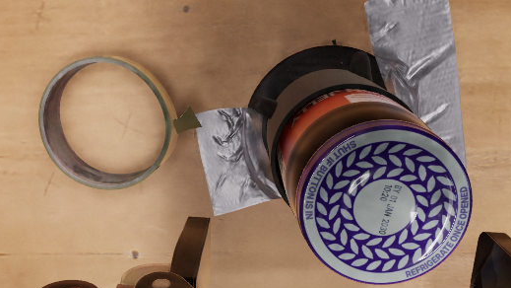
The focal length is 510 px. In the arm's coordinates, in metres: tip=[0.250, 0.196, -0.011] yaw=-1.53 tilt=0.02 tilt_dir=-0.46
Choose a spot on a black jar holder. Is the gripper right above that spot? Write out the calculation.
Black jar holder: pixel (255, 131)
Spot straight below the gripper: (320, 206)
Error right in the picture ≈ -0.023 m
Error up in the picture ≈ 0.000 m
Picture right, in the arm's axes = (cos(yaw), sin(yaw)) = (cos(-1.53), sin(-1.53)) = (0.041, -0.999)
Picture up, in the arm's axes = (-sin(yaw), cos(yaw)) = (0.999, 0.041)
Move = error right · picture right + error up · picture up = -0.023 · (0.041, -0.999) + 0.000 · (0.999, 0.041) = (-0.001, 0.023) m
Goal = tip + move = (0.250, 0.196) + (-0.001, 0.023) = (0.249, 0.219) m
Length of the move = √((-0.001)² + 0.023²) = 0.023 m
Lined up (within 0.02 m)? 0.023 ≥ 0.02, so no
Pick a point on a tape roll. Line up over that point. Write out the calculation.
Tape roll: pixel (83, 171)
Spot straight below the gripper: (320, 206)
Error right in the picture ≈ -0.132 m
Error up in the picture ≈ -0.028 m (as if seen from straight overhead; perspective puts the point's pixel above the landing spot)
Picture right, in the arm's axes = (cos(yaw), sin(yaw)) = (cos(-1.53), sin(-1.53)) = (0.041, -0.999)
Picture up, in the arm's axes = (-sin(yaw), cos(yaw)) = (0.999, 0.041)
Move = error right · picture right + error up · picture up = -0.132 · (0.041, -0.999) + (-0.028) · (0.999, 0.041) = (-0.033, 0.131) m
Goal = tip + move = (0.250, 0.196) + (-0.033, 0.131) = (0.217, 0.327) m
Length of the move = √((-0.033)² + 0.131²) = 0.135 m
Lined up before moving (within 0.02 m)? 0.135 ≥ 0.02, so no
